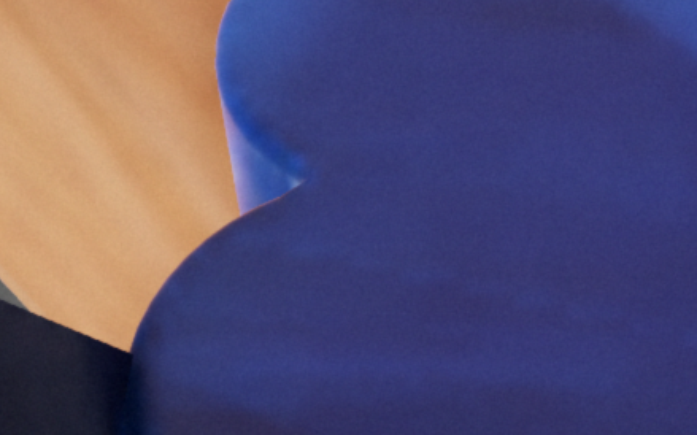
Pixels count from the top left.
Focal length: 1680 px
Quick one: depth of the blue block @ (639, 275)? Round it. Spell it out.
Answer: Seven centimetres.
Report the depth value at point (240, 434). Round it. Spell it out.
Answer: Six centimetres.
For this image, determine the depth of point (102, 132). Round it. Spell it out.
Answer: Eleven centimetres.
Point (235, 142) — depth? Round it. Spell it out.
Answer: Seven centimetres.
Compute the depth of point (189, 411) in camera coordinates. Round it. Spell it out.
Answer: Six centimetres.
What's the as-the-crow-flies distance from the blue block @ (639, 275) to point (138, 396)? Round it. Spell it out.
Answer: Two centimetres.
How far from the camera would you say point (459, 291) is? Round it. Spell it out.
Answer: Seven centimetres.
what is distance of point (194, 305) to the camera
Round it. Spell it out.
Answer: Seven centimetres.
